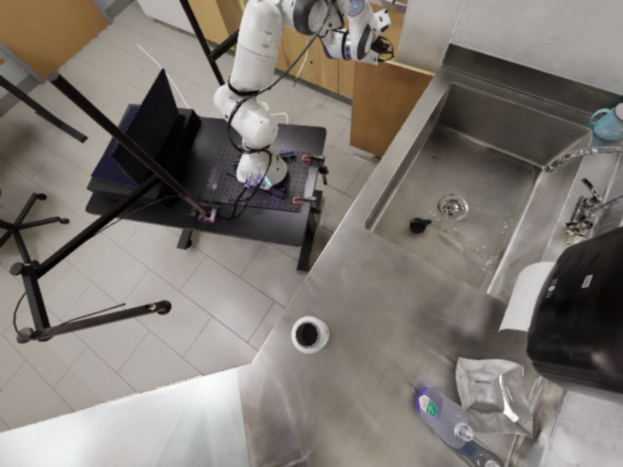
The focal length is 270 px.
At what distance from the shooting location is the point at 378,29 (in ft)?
3.424

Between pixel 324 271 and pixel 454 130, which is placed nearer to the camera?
pixel 324 271

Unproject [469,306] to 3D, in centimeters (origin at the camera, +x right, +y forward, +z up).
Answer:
(50.3, 86.1, -23.4)

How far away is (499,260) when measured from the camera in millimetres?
1136

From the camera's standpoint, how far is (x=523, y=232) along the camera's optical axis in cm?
110.7

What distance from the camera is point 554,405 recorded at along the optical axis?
0.688 metres

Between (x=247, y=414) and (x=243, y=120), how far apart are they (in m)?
0.890

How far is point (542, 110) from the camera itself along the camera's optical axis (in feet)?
3.540

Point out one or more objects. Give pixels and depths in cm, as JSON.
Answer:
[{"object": "blue mug", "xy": [609, 126], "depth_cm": 96.8}, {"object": "silver tray", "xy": [484, 382], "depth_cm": 78.6}, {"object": "faucet", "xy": [579, 212], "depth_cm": 90.5}, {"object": "dish soap bottle", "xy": [440, 419], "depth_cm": 60.6}, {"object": "black stand", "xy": [183, 144], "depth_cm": 126.4}]

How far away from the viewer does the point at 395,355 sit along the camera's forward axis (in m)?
0.835

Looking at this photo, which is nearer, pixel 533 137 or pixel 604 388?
pixel 604 388

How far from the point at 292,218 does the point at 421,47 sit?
0.961m

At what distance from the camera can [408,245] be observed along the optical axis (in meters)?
1.199

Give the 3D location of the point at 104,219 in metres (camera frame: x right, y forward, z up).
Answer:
(-0.637, 0.834, 0.043)

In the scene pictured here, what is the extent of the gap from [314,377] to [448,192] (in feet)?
3.287

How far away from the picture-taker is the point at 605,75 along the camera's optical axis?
0.935 m

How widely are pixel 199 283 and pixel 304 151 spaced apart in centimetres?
121.4

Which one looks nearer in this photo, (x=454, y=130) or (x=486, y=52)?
(x=486, y=52)
